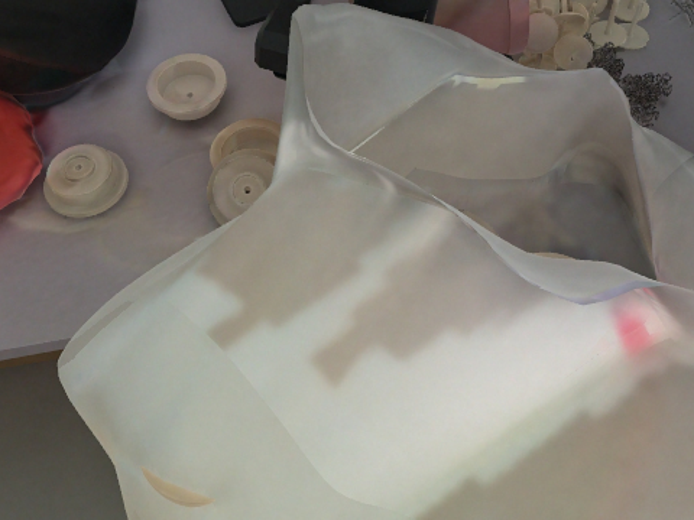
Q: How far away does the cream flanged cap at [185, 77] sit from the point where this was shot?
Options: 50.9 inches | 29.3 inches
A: 29.3 inches
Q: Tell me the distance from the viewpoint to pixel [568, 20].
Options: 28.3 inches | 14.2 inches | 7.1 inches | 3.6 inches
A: 28.3 inches
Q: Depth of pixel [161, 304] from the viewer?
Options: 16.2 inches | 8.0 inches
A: 16.2 inches
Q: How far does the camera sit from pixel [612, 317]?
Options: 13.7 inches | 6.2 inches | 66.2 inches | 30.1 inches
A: 13.7 inches
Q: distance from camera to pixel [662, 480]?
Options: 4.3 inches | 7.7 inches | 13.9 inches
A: 13.9 inches
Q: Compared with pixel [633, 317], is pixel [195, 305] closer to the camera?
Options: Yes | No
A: No
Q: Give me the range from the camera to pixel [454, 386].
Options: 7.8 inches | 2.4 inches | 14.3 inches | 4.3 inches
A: 14.3 inches
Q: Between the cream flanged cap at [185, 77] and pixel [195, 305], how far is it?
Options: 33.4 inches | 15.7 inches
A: 15.7 inches
